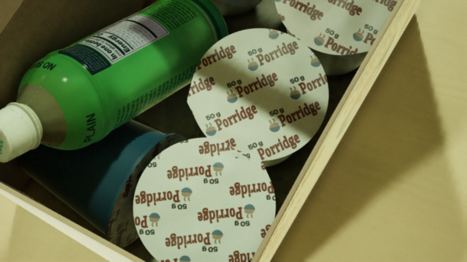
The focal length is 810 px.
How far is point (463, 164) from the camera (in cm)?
63.7
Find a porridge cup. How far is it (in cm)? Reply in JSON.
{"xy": [232, 105], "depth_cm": 55.4}
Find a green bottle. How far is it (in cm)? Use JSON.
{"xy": [57, 88], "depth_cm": 50.7}
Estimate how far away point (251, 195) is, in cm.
54.0
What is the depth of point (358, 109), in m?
0.648
